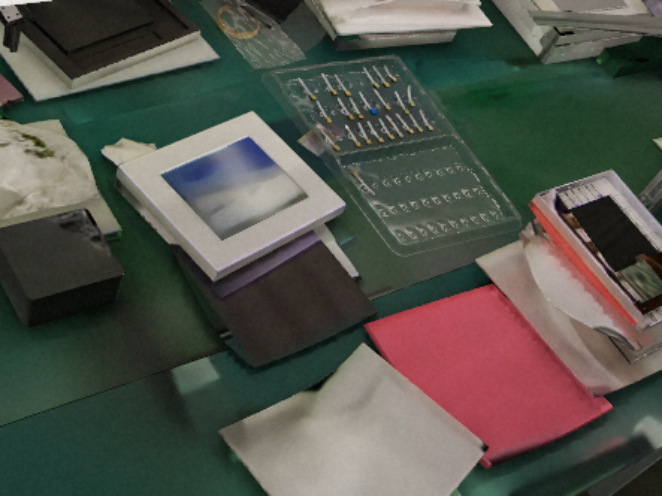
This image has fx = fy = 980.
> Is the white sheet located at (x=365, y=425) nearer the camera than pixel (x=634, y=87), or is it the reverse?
white sheet located at (x=365, y=425)
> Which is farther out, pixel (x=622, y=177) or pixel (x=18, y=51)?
pixel (x=622, y=177)
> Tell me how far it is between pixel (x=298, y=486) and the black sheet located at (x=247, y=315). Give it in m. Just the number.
0.30
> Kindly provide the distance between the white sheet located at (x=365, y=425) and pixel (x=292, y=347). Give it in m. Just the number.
0.17
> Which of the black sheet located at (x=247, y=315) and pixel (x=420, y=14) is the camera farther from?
pixel (x=420, y=14)
